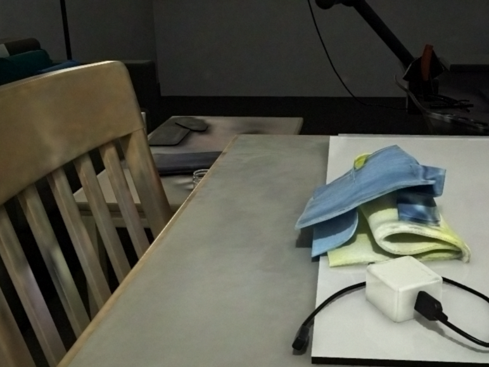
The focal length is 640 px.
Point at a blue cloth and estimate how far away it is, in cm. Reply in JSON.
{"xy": [336, 196], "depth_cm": 63.6}
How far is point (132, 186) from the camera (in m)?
1.787
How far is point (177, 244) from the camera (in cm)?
61.4
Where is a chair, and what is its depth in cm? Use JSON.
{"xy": [54, 113], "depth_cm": 71.9}
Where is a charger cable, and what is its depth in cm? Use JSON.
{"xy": [465, 288], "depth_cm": 50.7}
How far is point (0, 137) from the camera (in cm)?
61.4
